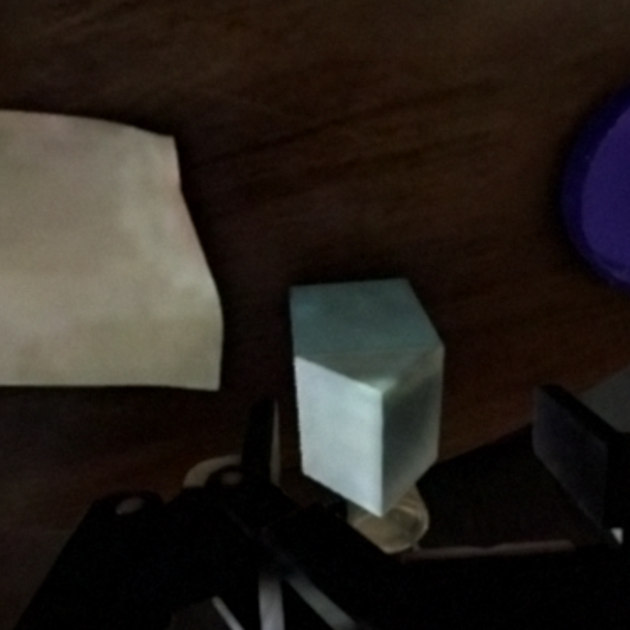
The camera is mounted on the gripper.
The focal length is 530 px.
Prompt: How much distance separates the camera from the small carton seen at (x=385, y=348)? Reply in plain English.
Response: Estimated at 179 millimetres.

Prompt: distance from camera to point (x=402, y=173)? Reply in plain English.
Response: Depth: 204 millimetres.

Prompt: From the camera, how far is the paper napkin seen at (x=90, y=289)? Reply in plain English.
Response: The depth is 211 millimetres.

